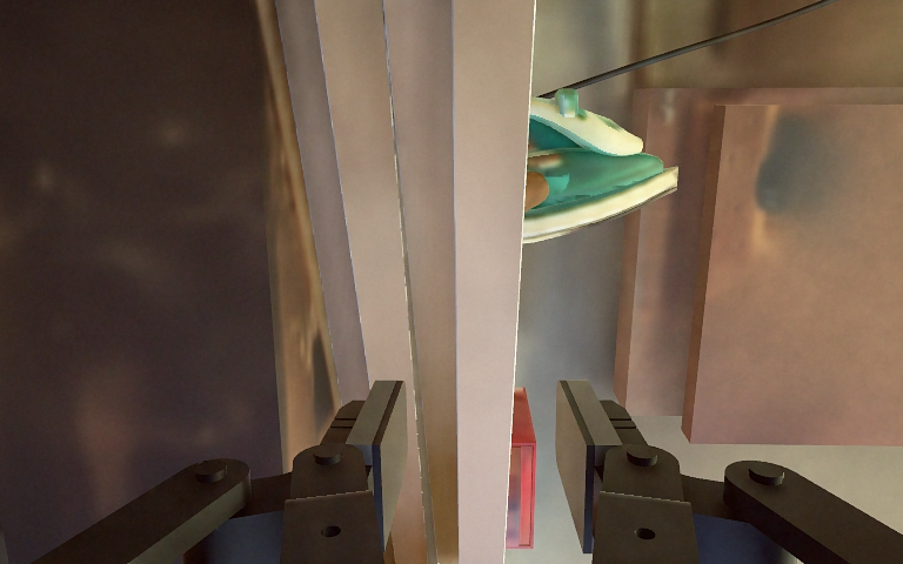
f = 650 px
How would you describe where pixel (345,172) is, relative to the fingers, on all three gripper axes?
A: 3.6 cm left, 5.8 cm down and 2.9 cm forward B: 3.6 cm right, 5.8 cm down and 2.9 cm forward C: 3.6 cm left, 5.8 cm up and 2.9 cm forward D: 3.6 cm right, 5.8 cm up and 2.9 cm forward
C

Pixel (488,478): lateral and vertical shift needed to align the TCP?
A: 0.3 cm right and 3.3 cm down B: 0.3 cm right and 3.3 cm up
A

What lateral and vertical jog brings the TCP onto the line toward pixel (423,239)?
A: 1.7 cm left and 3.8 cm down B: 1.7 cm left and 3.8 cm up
B

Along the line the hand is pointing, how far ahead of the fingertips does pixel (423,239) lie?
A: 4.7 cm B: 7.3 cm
A

